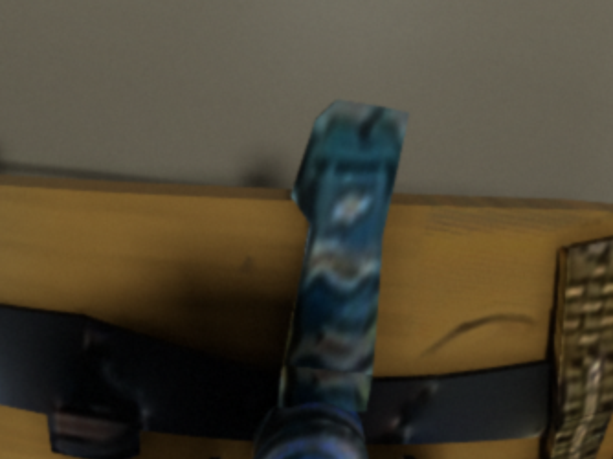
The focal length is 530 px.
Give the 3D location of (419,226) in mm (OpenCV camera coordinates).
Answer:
(25, 0, 117)

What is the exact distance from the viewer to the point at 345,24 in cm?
33.7

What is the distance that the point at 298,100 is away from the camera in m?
0.35

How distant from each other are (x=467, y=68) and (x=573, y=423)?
0.28 meters

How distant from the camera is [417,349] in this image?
126 millimetres

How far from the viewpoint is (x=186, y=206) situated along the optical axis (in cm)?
11.4

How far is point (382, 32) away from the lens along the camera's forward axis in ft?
1.11

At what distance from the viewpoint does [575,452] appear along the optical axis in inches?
5.18

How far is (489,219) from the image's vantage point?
0.12 meters

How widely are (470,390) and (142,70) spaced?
304 millimetres

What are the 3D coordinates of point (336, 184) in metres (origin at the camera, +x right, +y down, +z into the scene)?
(0.006, -0.009, 0.110)

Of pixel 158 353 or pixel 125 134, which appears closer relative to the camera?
pixel 158 353

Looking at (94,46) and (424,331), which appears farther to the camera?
(94,46)

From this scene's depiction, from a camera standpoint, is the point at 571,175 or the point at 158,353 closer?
the point at 158,353

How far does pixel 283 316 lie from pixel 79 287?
49 millimetres

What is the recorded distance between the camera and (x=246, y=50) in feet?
1.12
